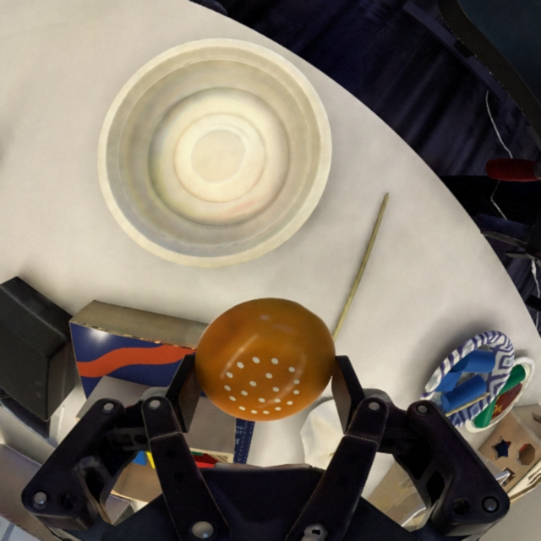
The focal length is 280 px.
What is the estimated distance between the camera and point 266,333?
0.116 m

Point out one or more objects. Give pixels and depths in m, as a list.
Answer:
- toy bun (263, 368): 0.116 m
- wooden skewer (385, 203): 0.223 m
- white bowl (215, 182): 0.212 m

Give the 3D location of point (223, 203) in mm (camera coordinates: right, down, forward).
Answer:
(-38, -54, 217)

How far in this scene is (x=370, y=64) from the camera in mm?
804

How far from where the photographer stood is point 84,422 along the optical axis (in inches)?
2.90

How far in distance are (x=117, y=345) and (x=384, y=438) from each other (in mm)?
214

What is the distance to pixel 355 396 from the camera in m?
0.100

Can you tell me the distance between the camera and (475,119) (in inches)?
33.84

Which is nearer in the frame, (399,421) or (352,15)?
(399,421)

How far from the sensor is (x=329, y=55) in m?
0.794

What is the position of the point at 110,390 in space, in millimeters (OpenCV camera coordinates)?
(-142, 106, 203)

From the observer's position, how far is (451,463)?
0.189 feet

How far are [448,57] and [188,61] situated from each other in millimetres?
1302

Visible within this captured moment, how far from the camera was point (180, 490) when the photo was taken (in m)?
0.052

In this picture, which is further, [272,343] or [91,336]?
[91,336]

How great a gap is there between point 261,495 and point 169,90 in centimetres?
23.2

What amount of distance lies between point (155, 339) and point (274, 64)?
0.224 metres

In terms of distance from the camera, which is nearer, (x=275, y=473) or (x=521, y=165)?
(x=275, y=473)
